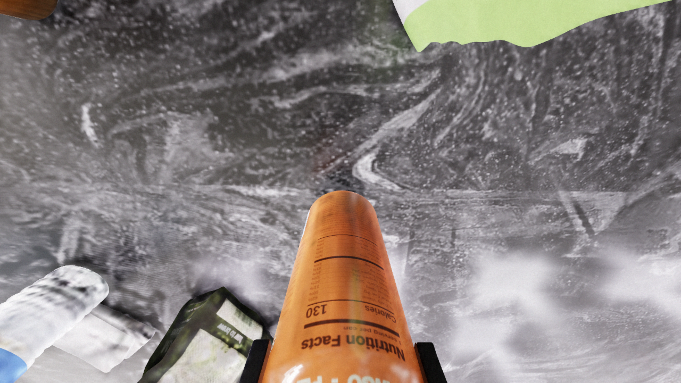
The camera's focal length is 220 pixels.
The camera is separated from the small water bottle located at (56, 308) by 23.6cm.
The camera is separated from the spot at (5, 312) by 21.5cm.
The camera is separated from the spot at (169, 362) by 22.8cm.
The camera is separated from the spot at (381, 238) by 15.6cm.
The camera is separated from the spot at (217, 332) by 26.5cm.
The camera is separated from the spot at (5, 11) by 14.8cm.
